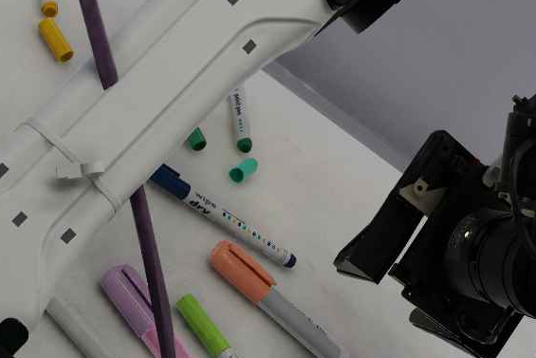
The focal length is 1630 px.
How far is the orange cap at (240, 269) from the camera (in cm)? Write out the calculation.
True span ≈ 4.7 cm
Endpoints: (215, 246), (267, 293)
Span in the image = sqrt((267 - 215)^2 + (293 - 246)^2) = 70 px
Depth = focal length * true span / span in the image = 1630 * 4.7 / 70 = 109.4 cm
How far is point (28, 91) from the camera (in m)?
1.06
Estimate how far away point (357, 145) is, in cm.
142.7
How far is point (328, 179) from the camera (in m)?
1.33
